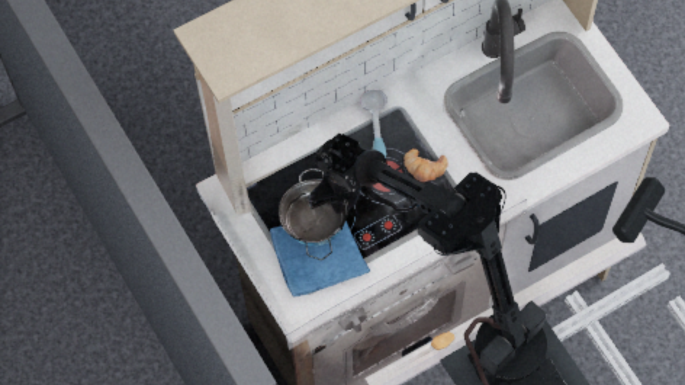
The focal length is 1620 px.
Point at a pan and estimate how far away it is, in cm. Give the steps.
Position in the image: (295, 218)
Edges: (291, 187), (336, 235)
Apparent size = √((336 - 291)² + (235 - 187)²) = 66 px
Actual size ≈ 9.9 cm
Distance from the camera = focal length · actual size / apparent size = 1620 · 9.9 / 66 = 243.0 cm
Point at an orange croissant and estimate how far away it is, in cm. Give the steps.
Position in the image: (420, 164)
Edges: (403, 162), (445, 171)
Apparent size = √((445 - 403)² + (171 - 162)²) = 43 px
Actual size ≈ 6.3 cm
Distance from the camera = focal length · actual size / apparent size = 1620 · 6.3 / 43 = 237.3 cm
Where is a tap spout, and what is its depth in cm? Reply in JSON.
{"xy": [504, 19], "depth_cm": 228.6}
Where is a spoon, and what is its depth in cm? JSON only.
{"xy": [378, 103], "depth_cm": 243.4}
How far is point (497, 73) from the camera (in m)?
2.485
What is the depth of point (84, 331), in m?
2.942
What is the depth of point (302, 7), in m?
1.999
